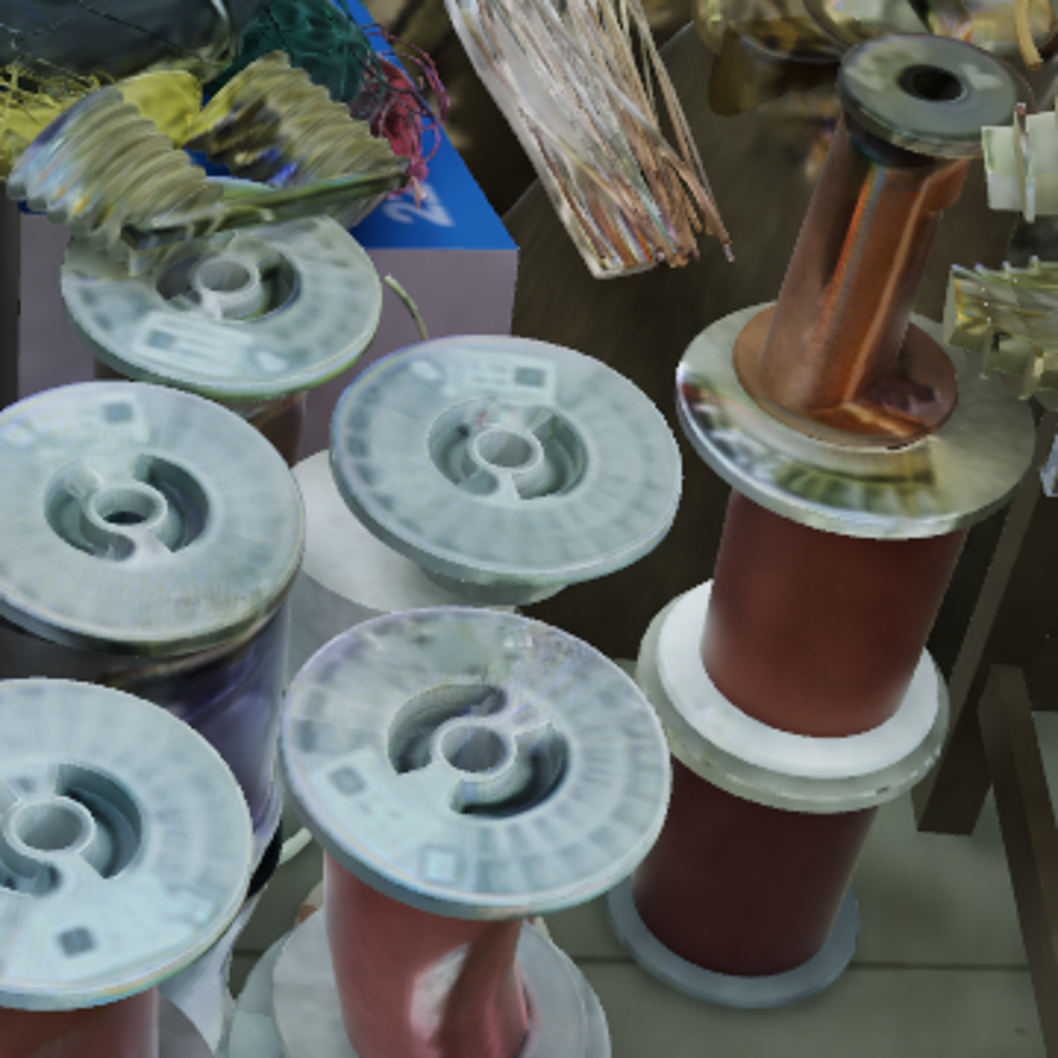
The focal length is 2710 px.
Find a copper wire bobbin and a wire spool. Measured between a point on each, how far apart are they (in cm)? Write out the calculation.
Copper wire bobbin: at (894, 121), depth ≈ 143.2 cm
Wire spool: at (830, 542), depth ≈ 157.4 cm
Gap across the image ≈ 22.3 cm
Depth gap = 157.4 − 143.2 = 14.2 cm
Straight-line distance = √(gap across the image² + depth gap²) = √(22.3² + 14.2²) = 26.4 cm
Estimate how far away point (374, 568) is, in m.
1.574
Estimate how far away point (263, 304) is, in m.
1.648
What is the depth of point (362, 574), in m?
1.568
